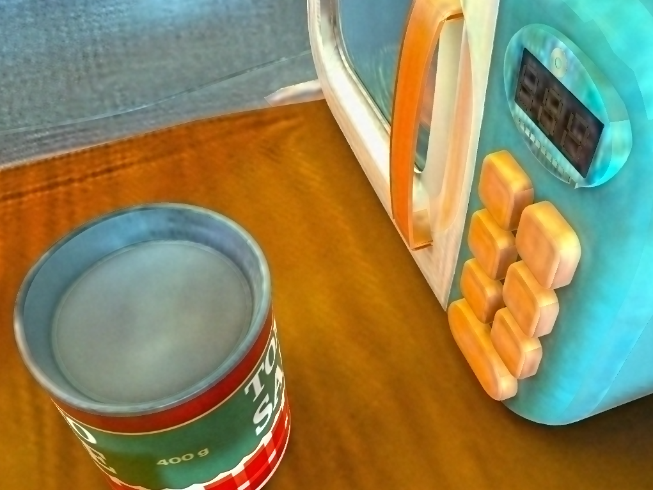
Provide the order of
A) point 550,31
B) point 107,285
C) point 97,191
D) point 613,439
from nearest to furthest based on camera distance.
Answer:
point 550,31
point 107,285
point 613,439
point 97,191

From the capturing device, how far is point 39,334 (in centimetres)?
18.0

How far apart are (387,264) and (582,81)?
0.515 ft

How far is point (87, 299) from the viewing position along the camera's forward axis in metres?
0.192

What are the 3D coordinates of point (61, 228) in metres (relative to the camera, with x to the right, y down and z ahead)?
(-0.119, -0.007, 0.306)

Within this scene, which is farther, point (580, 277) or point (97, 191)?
point (97, 191)

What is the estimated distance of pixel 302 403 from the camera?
0.247m

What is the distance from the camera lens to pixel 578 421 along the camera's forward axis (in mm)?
239

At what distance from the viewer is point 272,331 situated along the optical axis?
0.622 feet

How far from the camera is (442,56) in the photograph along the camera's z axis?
21.6 cm

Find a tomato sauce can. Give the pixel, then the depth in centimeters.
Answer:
[192, 366], 17.8 centimeters

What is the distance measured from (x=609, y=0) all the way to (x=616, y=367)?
0.093 m

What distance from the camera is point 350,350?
26.1 cm

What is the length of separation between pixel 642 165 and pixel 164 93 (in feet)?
1.348

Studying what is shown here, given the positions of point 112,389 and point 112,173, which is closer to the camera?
point 112,389

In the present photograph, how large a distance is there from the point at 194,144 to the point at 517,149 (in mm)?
202

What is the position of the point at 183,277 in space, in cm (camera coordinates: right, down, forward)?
(-4.1, 1.0, 19.7)

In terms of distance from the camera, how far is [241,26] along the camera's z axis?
1.568 feet
